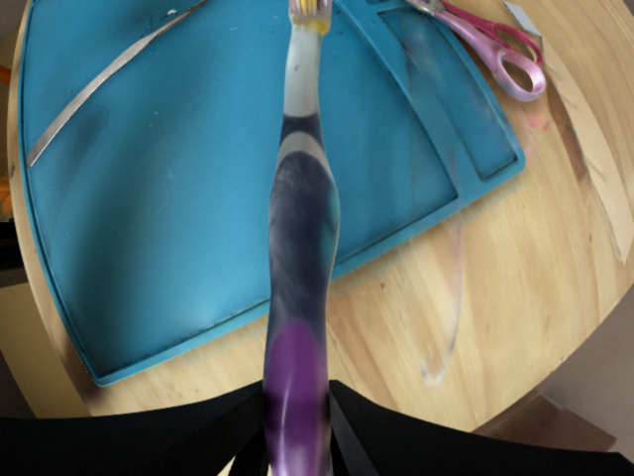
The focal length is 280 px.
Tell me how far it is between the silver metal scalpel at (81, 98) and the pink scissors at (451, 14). About 19.0 centimetres
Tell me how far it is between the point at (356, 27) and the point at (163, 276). About 13.5 centimetres
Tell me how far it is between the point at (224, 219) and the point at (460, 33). About 13.6 centimetres
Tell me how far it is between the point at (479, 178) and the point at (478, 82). About 4.5 centimetres
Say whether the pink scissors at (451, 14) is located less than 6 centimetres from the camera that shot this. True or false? False
